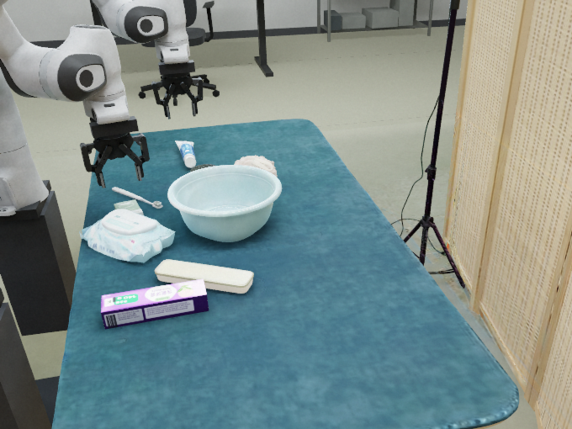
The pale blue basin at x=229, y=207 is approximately 22cm in width.
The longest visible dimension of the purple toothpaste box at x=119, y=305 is 18cm.
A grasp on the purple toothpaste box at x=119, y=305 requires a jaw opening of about 6cm.
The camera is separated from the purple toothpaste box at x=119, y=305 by 104cm.
